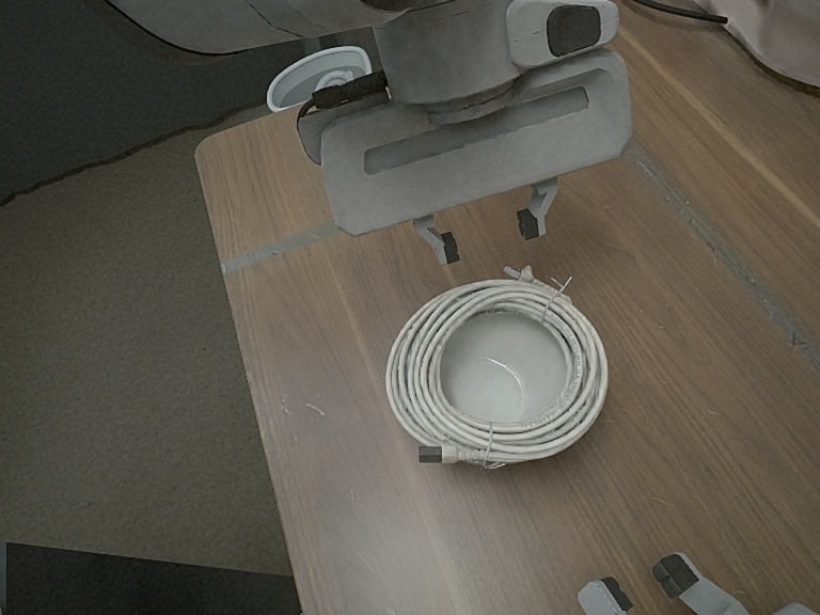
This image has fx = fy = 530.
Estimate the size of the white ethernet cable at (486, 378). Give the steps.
Physical size ~ 16.0 cm
Edges: (396, 417), (596, 331)
Apparent size = sqrt((596 - 396)**2 + (417 - 331)**2) = 218 px
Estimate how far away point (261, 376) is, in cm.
50.0
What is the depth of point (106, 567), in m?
0.567
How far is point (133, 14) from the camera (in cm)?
23.9
